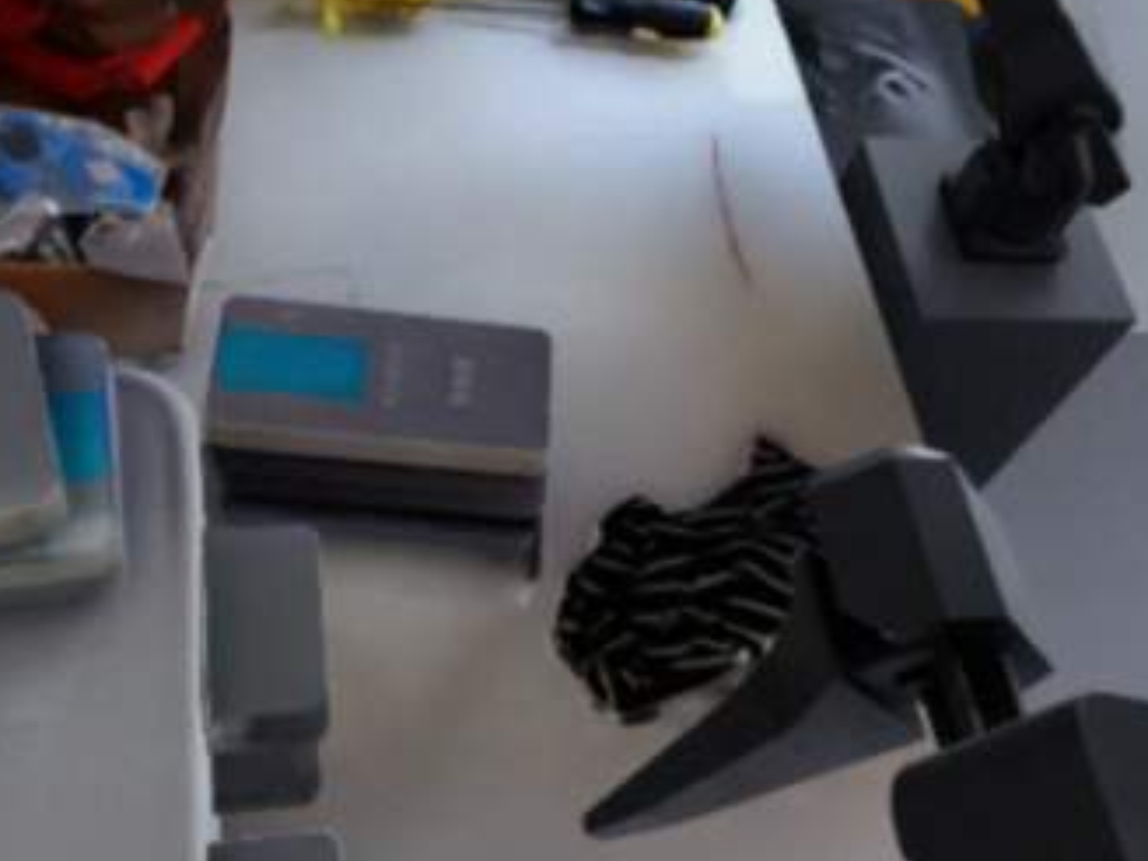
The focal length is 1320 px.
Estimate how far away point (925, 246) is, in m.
0.783
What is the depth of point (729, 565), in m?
0.614
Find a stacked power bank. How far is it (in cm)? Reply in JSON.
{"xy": [390, 530], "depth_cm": 59.8}
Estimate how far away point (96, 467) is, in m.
0.333
